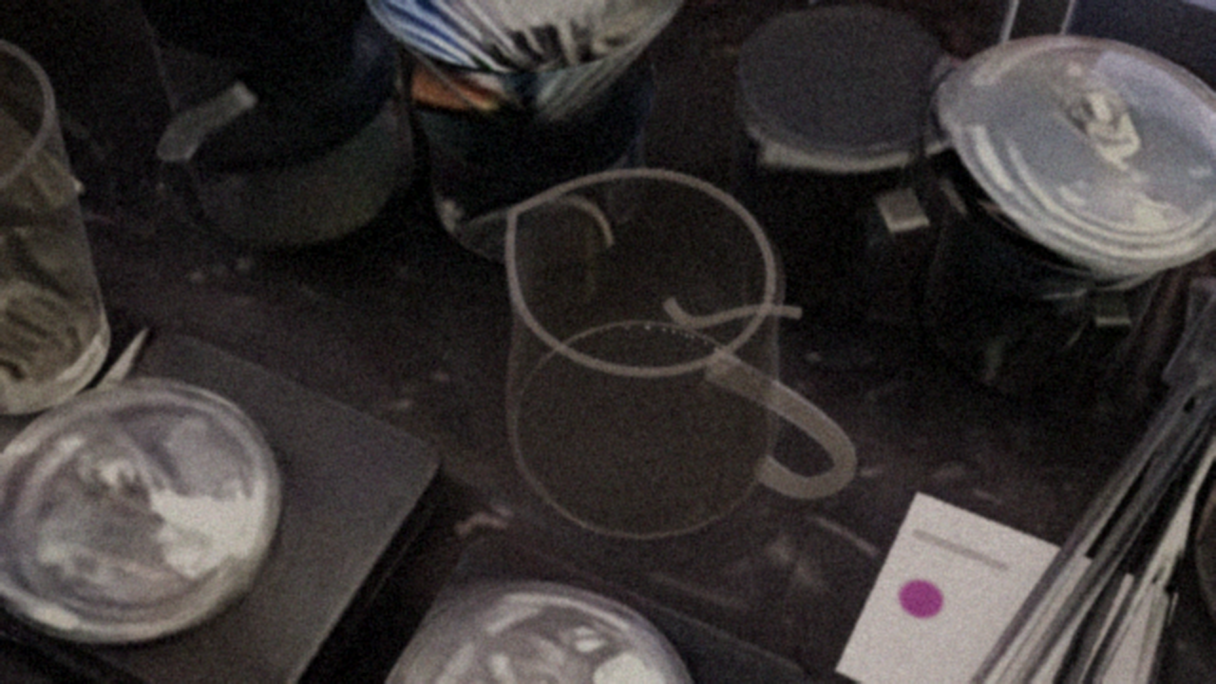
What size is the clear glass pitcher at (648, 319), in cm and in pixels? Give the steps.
Actual span ≈ 13.1 cm
Endpoints: (609, 171), (703, 526)
Apparent span = √((703 - 609)² + (526 - 171)²) = 367 px
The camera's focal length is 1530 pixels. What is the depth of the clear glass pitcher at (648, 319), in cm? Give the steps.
Depth = focal length × actual span / apparent span = 1530 × 13.1 / 367 = 54.6 cm
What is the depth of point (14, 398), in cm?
57.8
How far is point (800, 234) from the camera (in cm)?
57.7
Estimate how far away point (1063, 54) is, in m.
0.548
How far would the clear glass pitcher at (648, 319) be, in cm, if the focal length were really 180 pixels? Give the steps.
Depth = focal length × actual span / apparent span = 180 × 13.1 / 367 = 6.4 cm
